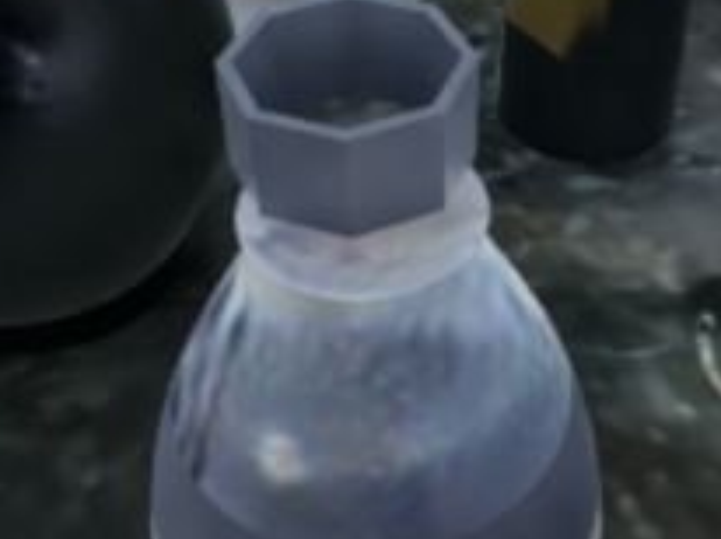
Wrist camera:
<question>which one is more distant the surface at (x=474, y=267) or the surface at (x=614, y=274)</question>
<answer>surface at (x=614, y=274)</answer>
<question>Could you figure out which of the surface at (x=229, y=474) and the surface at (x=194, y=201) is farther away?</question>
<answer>surface at (x=194, y=201)</answer>
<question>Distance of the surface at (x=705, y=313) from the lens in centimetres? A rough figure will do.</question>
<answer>37</answer>
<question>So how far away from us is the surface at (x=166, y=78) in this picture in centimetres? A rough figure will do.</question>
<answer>30</answer>
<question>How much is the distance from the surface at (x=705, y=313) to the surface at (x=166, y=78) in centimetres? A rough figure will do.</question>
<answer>18</answer>
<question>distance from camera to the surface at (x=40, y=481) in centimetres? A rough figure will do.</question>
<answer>33</answer>
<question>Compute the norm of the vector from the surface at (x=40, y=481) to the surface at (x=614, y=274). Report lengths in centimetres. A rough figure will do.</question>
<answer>18</answer>
